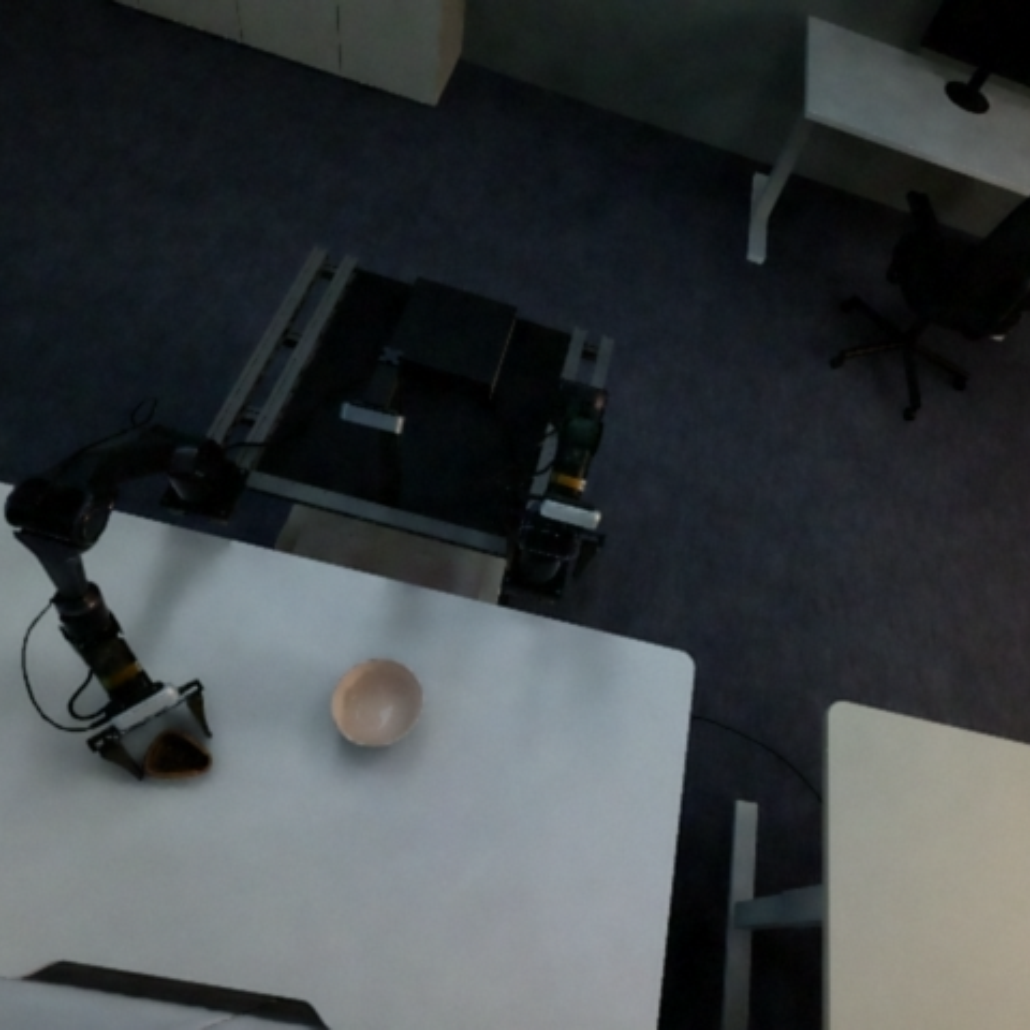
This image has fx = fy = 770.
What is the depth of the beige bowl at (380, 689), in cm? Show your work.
Physical size ≈ 14.5 cm
Opposite edges: (346, 671), (407, 732)
Size in pixels = √((407 − 346)² + (732 − 671)²) = 86 px
Depth = focal length × physical size ÷ size in pixels = 770 × 14.5 ÷ 86 = 129.8 cm
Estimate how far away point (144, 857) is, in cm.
114.1
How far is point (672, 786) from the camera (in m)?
1.40
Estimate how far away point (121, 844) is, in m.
1.14
